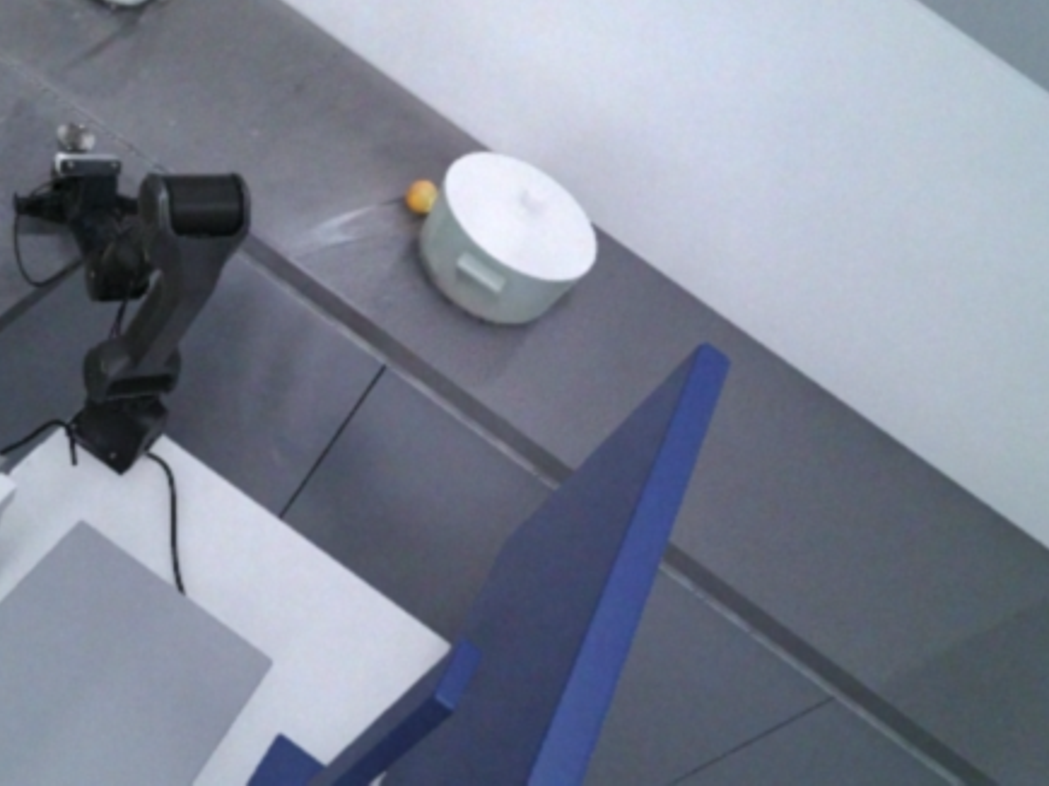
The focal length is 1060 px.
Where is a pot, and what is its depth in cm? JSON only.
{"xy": [500, 288], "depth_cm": 150.4}
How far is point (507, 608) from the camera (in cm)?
83.3
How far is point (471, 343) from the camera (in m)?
1.58
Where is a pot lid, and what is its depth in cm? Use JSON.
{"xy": [490, 191], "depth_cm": 156.8}
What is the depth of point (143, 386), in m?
1.22
